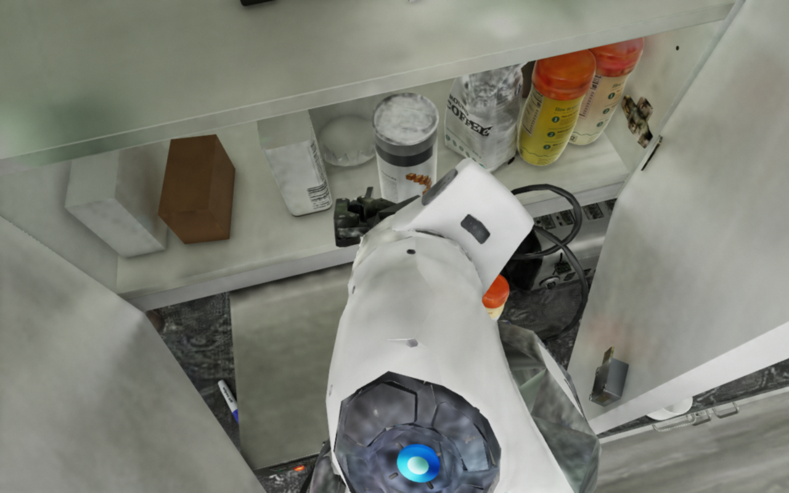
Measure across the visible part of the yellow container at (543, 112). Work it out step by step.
Real span ≈ 7.3 cm
Edges: (521, 115), (572, 132)
Span in pixels = sqrt((572 - 521)^2 + (132 - 115)^2) = 54 px
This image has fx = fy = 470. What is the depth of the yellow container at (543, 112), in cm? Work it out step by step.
Distance = focal length * real span / span in pixels = 470 * 7.3 / 54 = 63.5 cm
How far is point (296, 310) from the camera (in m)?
0.705
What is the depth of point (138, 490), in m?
0.316
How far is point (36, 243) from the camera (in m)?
0.502
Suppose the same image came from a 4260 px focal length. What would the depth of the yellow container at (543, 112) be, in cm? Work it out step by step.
Distance = focal length * real span / span in pixels = 4260 * 7.3 / 54 = 575.9 cm
